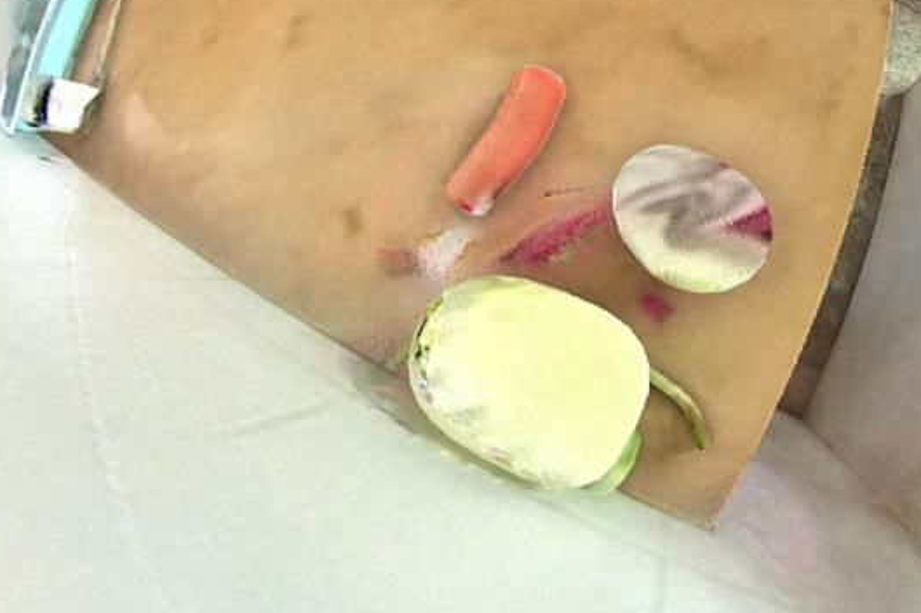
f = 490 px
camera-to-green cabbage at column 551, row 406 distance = 8.6 inches
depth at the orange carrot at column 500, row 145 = 10.8 inches
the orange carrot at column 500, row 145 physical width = 1.3 inches
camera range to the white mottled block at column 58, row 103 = 17.5 inches
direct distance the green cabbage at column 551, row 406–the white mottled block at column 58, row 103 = 30.4 inches
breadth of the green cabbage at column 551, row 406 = 4.6 inches
